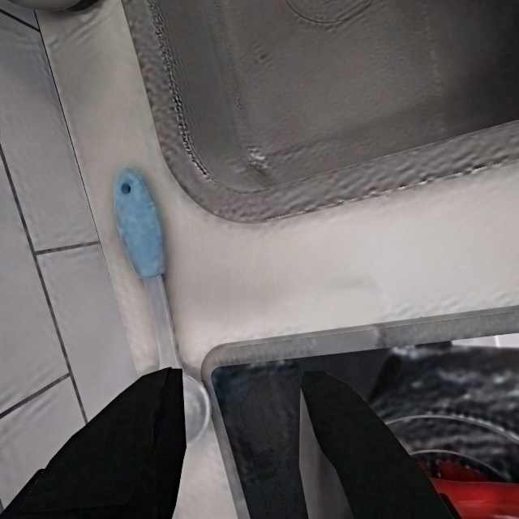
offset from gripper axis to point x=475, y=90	Right: 11.3 cm, up: 11.2 cm.
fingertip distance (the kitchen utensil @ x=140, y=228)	9.1 cm.
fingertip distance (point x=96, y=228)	11.7 cm.
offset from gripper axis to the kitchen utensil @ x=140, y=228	Left: 4.7 cm, up: 4.6 cm.
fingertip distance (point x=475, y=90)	18.6 cm.
